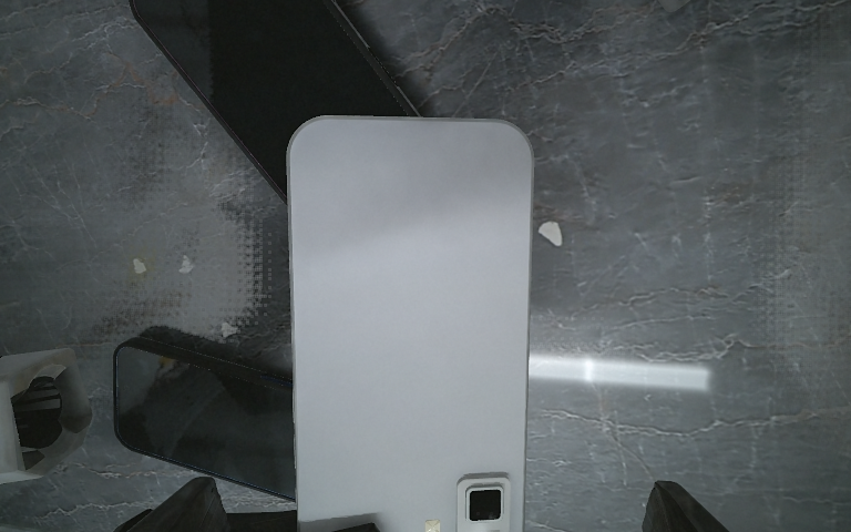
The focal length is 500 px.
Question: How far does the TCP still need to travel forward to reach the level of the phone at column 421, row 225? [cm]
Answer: Approx. 7.0cm.

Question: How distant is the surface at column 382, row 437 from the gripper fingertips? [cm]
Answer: Approx. 5.7cm.

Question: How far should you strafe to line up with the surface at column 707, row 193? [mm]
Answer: Right 114mm.

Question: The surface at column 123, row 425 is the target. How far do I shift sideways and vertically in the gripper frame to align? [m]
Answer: Left 0.183m, down 0.130m.

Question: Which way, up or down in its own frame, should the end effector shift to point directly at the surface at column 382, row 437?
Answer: Down.

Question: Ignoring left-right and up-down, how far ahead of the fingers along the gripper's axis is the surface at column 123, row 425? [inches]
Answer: Approx. 6.1in.

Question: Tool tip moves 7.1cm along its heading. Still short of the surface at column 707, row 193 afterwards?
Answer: Yes.

